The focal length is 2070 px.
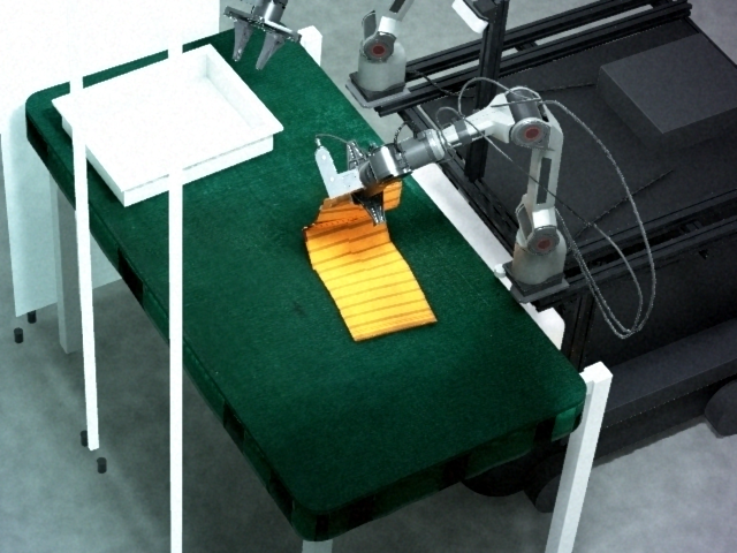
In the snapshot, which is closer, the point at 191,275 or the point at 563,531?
the point at 191,275

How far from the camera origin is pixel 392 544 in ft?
14.664

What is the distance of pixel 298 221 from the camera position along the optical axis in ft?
13.369

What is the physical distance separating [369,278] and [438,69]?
0.630 metres

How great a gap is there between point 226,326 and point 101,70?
0.766 m

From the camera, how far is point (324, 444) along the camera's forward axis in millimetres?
3692

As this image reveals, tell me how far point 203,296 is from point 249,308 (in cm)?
9.1

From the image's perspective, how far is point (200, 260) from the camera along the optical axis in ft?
13.070

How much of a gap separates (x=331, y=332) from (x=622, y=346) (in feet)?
2.861

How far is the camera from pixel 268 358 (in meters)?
3.823

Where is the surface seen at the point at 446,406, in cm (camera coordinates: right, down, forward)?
(14.2, 23.6, 377.2)

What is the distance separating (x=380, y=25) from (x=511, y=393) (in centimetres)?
82.1

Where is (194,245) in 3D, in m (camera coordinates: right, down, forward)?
(-0.338, -0.059, 4.010)

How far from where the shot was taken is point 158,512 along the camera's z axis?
4.488 metres

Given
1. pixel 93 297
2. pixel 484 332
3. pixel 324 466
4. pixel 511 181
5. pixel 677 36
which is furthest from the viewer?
pixel 93 297

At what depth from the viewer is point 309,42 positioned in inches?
177.39

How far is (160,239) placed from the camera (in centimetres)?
401.7

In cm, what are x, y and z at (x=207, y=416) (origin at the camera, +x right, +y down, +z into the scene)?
(-36.3, 31.6, 468.1)

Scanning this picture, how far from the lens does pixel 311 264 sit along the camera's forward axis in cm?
399.7

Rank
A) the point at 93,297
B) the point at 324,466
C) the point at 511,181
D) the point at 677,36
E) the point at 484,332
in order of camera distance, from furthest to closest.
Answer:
the point at 93,297 → the point at 677,36 → the point at 511,181 → the point at 484,332 → the point at 324,466

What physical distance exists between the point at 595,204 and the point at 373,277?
1.638ft

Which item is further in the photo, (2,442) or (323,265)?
(2,442)
